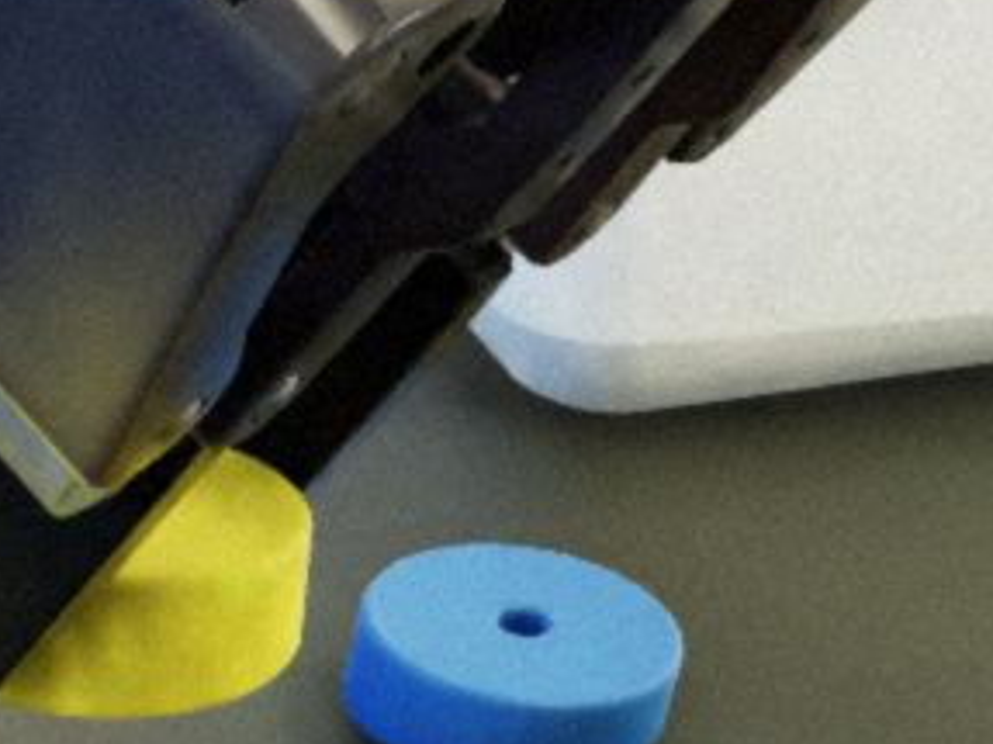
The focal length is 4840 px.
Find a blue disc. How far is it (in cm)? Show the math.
Position in the image: (517, 628)
Opposite edges: (356, 626), (667, 704)
Size in the image = sqrt((667 - 356)^2 + (704 - 626)^2) = 321 px
Actual size ≈ 3.5 cm
Depth = focal length * actual size / size in the image = 4840 * 3.5 / 321 = 52.8 cm
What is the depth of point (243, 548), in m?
0.40
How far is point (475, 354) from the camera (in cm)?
63.2
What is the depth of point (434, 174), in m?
0.35
